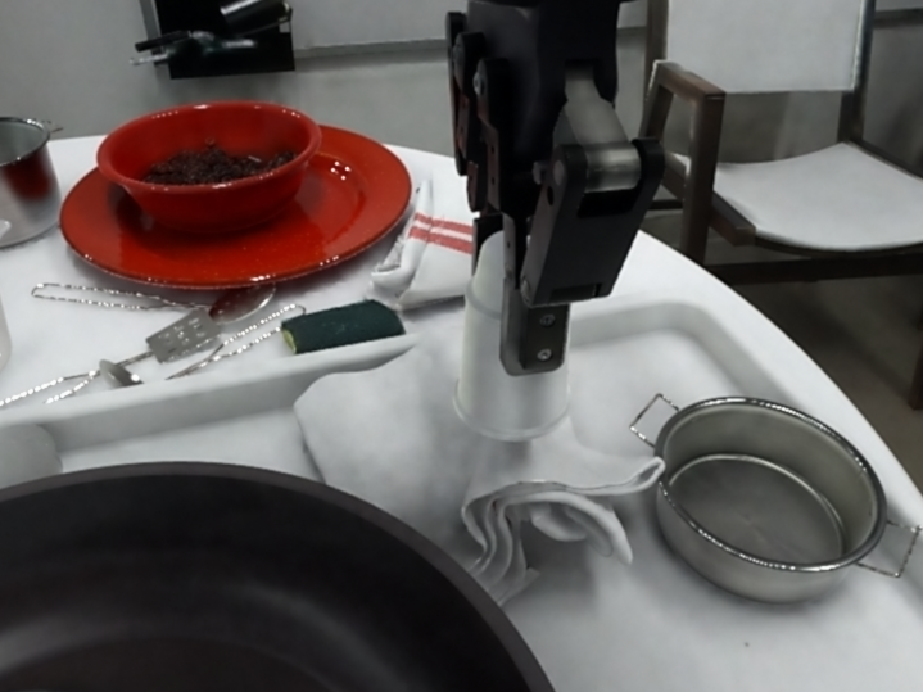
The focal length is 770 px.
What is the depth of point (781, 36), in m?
1.542
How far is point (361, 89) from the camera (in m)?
1.529
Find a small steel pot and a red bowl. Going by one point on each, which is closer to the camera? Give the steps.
Small steel pot: pixel (755, 515), depth: about 36.8 cm
Red bowl: pixel (229, 211), depth: about 54.8 cm
Depths: 36.8 < 54.8
Closer: small steel pot
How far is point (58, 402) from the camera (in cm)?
38.6
